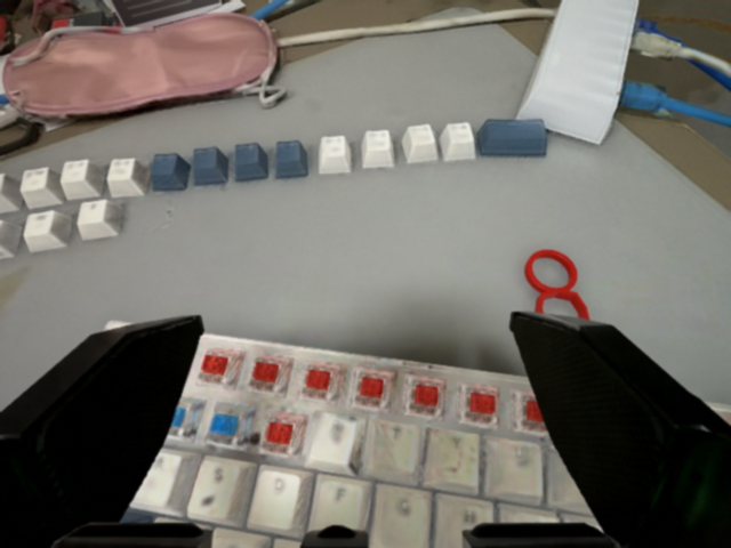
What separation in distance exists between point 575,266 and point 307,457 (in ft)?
0.472

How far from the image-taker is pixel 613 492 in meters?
0.062

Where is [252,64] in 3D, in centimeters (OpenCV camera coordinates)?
(-7.2, -13.4, 24.6)

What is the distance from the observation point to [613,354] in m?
0.065

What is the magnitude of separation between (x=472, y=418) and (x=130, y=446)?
102 millimetres

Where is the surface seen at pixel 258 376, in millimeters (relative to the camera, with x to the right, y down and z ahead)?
(-39, 37, 139)

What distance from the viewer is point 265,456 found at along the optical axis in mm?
134

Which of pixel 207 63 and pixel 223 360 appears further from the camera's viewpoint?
pixel 207 63

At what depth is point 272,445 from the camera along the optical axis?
130 mm

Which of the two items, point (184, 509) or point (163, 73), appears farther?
point (163, 73)

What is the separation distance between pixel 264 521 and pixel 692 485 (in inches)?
4.16

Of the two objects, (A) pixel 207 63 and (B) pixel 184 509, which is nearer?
(B) pixel 184 509

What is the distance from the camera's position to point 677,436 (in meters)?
0.051

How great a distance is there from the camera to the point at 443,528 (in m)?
0.114

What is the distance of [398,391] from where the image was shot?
14.2cm

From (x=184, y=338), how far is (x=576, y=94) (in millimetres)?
231

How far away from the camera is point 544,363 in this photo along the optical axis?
8.5 cm
